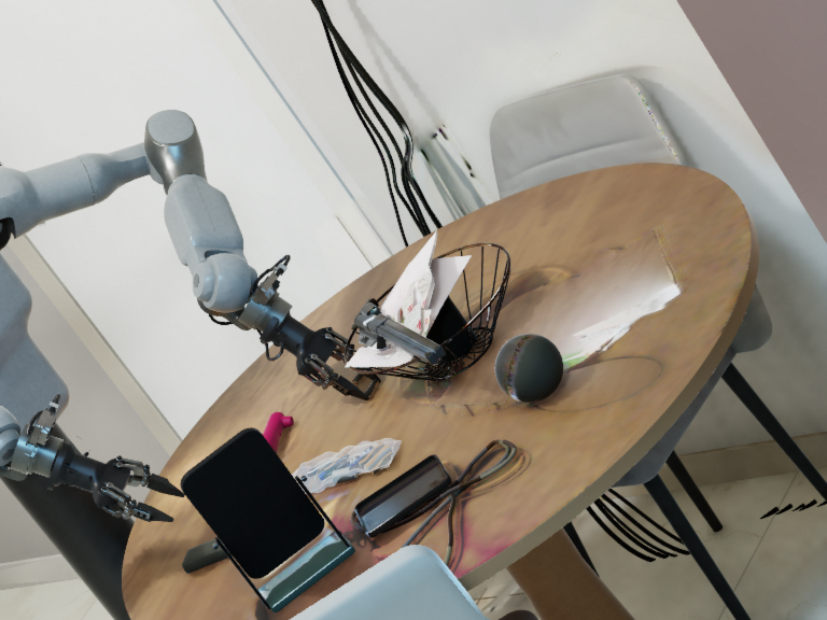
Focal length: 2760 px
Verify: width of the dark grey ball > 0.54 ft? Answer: no
